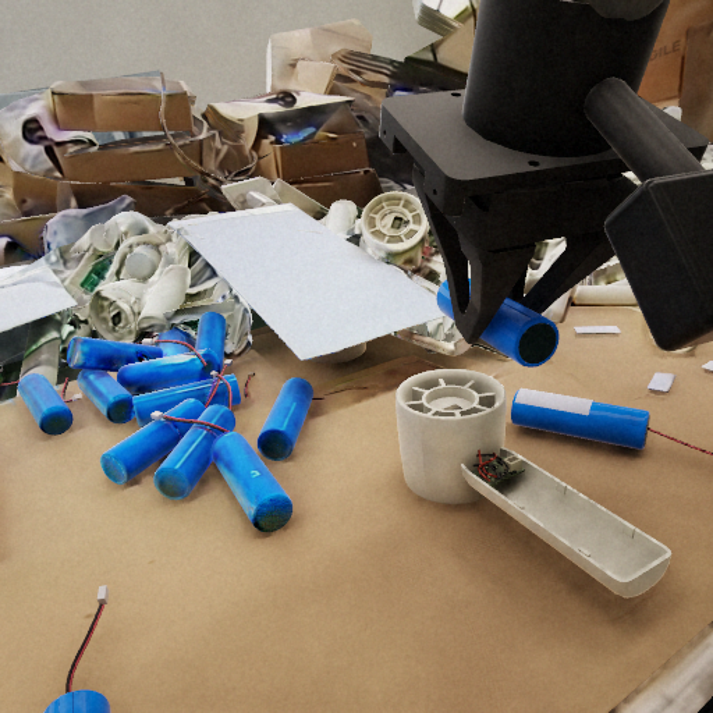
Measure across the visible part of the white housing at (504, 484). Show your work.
Actual span ≈ 14.4 cm
Edge pixels: (401, 383), (616, 594)
Span in the image = √((616 − 401)² + (594 − 383)²) = 301 px
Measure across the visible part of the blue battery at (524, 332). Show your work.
Actual span ≈ 2.2 cm
Edge pixels: (508, 357), (538, 313)
Span in the image = √((538 − 508)² + (357 − 313)²) = 53 px
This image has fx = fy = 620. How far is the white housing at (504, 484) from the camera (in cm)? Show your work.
Depth = focal length × actual span / span in the image = 620 × 14.4 / 301 = 29.7 cm
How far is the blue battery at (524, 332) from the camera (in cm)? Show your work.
Depth = focal length × actual span / span in the image = 620 × 2.2 / 53 = 25.7 cm
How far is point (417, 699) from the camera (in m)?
0.222
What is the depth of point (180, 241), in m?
0.578
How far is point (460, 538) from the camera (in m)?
0.296
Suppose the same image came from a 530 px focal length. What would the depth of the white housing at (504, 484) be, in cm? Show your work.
Depth = focal length × actual span / span in the image = 530 × 14.4 / 301 = 25.4 cm
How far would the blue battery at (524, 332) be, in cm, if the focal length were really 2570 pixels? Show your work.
Depth = focal length × actual span / span in the image = 2570 × 2.2 / 53 = 106.7 cm
